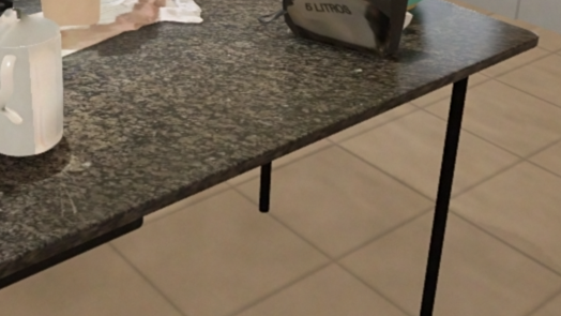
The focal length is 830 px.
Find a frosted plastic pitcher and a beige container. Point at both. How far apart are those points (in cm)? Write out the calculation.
Frosted plastic pitcher: pixel (11, 102), depth ≈ 119.0 cm
Beige container: pixel (67, 2), depth ≈ 157.6 cm
Difference across the image ≈ 15.9 cm
Depth difference = 157.6 − 119.0 = 38.6 cm
Total distance = √(difference across the image² + depth difference²) = √(15.9² + 38.6²) = 41.7 cm
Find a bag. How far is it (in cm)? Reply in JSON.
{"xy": [335, 15], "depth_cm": 162.0}
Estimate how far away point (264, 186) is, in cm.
242.9
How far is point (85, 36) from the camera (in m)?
1.646
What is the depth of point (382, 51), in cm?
160.4
